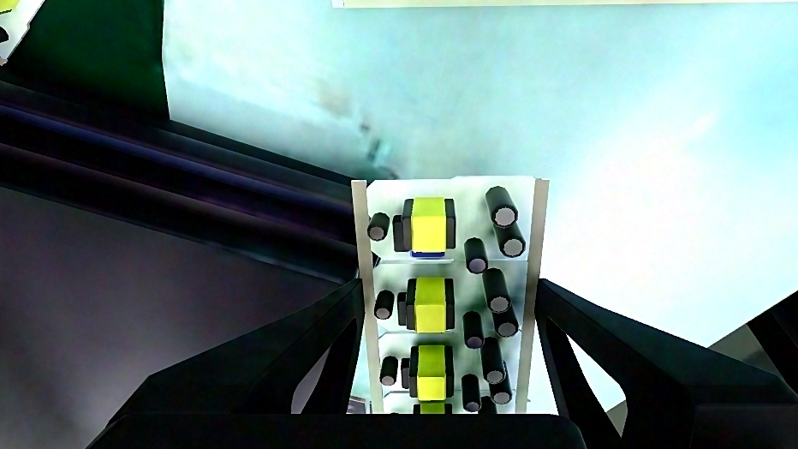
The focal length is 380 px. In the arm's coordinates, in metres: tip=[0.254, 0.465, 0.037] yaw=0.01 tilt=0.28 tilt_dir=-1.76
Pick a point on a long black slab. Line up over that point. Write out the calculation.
Long black slab: pixel (103, 170)
Going straight down, the gripper lands at: (454, 170)
Error right in the picture ~ -0.150 m
Error up in the picture ~ 0.022 m
Picture right, in the arm's axes = (cos(yaw), sin(yaw)) = (cos(0.01), sin(0.01)) = (1.000, 0.010)
Picture up, in the arm's axes = (-sin(yaw), cos(yaw)) = (-0.010, 1.000)
Move = error right * picture right + error up * picture up = -0.150 * (1.000, 0.010) + 0.022 * (-0.010, 1.000) = (-0.150, 0.020) m
Goal = tip + move = (0.254, 0.465) + (-0.150, 0.020) = (0.104, 0.485) m
Length of the move = sqrt((-0.150)**2 + 0.020**2) = 0.151 m
Lined up before moving (within 0.02 m)? 0.151 >= 0.02, so no
